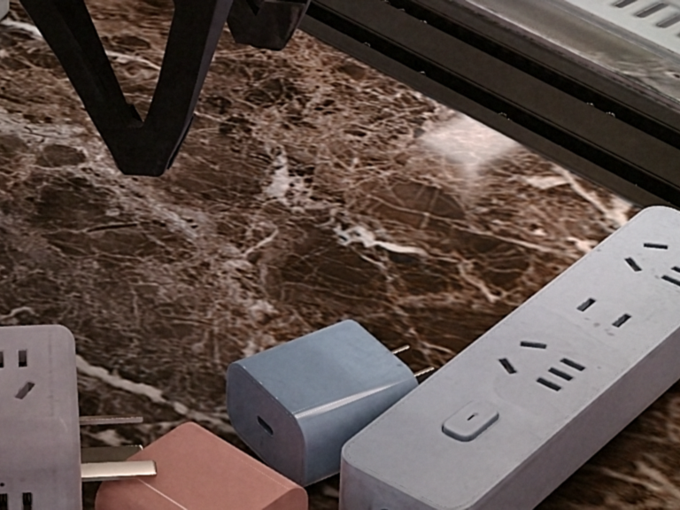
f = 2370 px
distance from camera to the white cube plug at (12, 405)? 62.9 cm
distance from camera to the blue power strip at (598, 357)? 70.8 cm
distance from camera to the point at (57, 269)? 78.4 cm
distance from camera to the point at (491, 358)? 70.6 cm
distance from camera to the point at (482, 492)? 65.4 cm
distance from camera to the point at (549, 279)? 79.1 cm
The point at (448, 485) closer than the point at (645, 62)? yes
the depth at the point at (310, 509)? 68.9 cm
